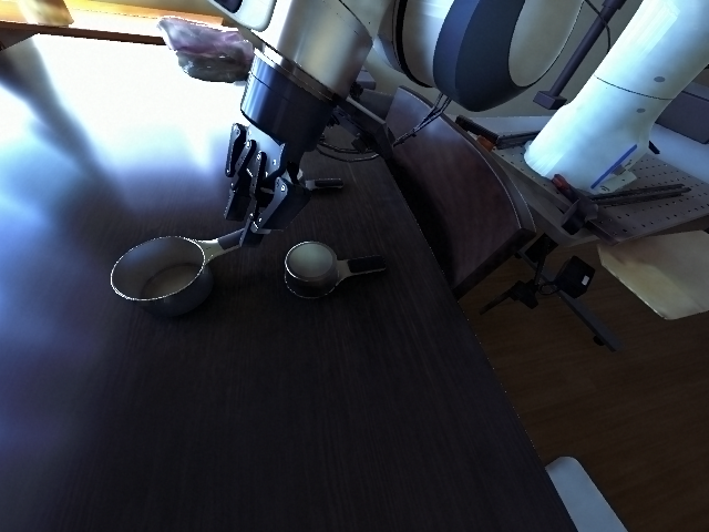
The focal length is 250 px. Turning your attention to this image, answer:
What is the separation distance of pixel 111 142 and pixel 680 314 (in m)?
0.927

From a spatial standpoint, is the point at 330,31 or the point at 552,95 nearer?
the point at 330,31

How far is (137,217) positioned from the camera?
36.5cm

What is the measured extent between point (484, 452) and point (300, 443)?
0.576ft

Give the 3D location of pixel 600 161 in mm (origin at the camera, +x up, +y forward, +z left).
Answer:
(172, 410, -405)

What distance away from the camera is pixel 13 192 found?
0.365 m

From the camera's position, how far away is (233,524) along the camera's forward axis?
7.52 inches

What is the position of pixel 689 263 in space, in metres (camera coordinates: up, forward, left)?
(0.004, 0.375, -0.504)

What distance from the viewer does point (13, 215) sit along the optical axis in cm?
34.0

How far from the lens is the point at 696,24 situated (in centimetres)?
29.4

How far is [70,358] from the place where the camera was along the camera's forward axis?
0.245 meters

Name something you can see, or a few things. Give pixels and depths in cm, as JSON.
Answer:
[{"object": "silver measuring cup", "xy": [316, 267], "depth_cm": 30.7}, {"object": "small black box", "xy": [579, 275], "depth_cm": 37.5}]

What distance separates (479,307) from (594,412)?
578 millimetres

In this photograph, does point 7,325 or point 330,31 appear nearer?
point 330,31

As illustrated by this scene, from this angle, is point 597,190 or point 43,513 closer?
point 43,513

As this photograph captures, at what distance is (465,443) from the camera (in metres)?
0.243

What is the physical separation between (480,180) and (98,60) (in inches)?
41.40

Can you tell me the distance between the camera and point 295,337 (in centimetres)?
28.6
